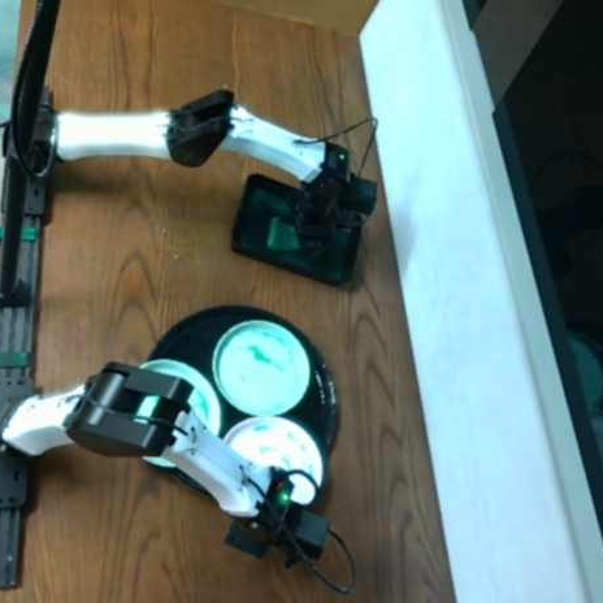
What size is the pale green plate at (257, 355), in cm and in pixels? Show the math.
True size ≈ 18.2 cm
Edge pixels: (213, 368), (308, 368)
Apparent size = 308 − 213 = 95 px
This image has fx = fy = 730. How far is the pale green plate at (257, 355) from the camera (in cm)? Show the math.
Depth = focal length × true size ÷ apparent size = 730 × 18.2 ÷ 95 = 139.9 cm
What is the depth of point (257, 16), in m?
1.824
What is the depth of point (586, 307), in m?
1.168
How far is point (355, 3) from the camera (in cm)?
185.2
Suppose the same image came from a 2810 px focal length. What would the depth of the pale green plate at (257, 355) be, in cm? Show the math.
Depth = focal length × true size ÷ apparent size = 2810 × 18.2 ÷ 95 = 538.3 cm
